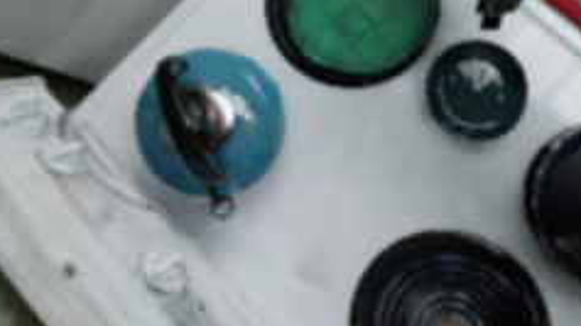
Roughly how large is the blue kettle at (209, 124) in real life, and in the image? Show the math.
True span ≈ 19.1 cm
Endpoints: (169, 190), (250, 59)
Span in the image = √((250 − 169)² + (190 − 59)²) = 154 px
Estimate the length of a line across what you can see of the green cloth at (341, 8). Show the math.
True span ≈ 20.2 cm
Endpoints: (287, 8), (435, 8)
Span in the image = 435 − 287 = 148 px
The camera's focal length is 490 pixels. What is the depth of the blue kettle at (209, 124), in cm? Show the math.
Distance from the camera = focal length × true span / span in the image = 490 × 19.1 / 154 = 60.8 cm
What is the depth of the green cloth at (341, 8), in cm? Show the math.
Distance from the camera = focal length × true span / span in the image = 490 × 20.2 / 148 = 66.9 cm
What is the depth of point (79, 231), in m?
0.477
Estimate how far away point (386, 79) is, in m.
0.676
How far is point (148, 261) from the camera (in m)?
0.488
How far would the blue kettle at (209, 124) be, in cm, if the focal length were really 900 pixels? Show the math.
Distance from the camera = focal length × true span / span in the image = 900 × 19.1 / 154 = 111.6 cm
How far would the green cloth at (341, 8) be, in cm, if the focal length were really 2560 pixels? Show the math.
Distance from the camera = focal length × true span / span in the image = 2560 × 20.2 / 148 = 349.4 cm
